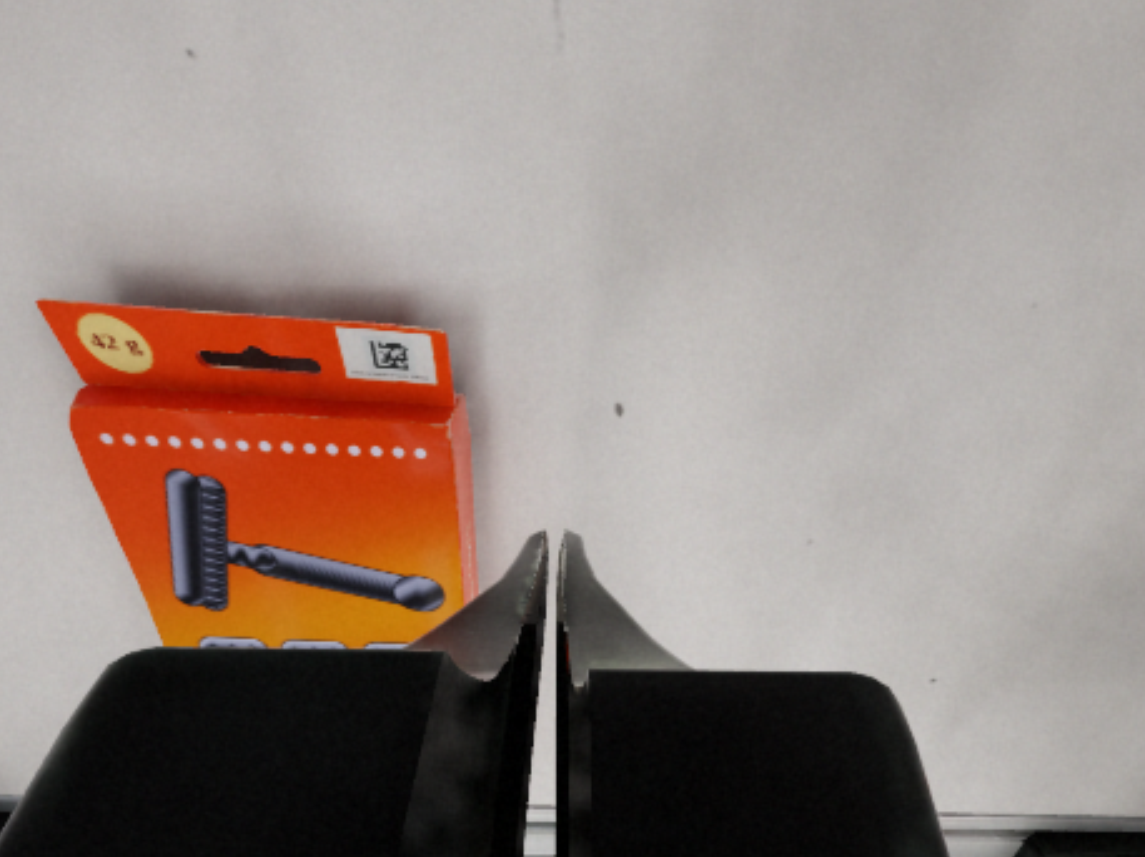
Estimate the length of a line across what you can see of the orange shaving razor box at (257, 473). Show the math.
True span: about 10.4 cm
Edge pixels: (88, 473), (473, 473)
Span in pixels = 473 - 88 = 385 px
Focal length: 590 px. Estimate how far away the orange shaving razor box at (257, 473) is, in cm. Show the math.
Distance = focal length * true span / span in pixels = 590 * 10.4 / 385 = 15.9 cm
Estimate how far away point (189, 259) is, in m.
0.157
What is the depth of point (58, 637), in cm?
22.4
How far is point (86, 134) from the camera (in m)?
0.143
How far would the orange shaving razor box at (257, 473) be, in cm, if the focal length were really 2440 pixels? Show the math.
Distance = focal length * true span / span in pixels = 2440 * 10.4 / 385 = 65.9 cm
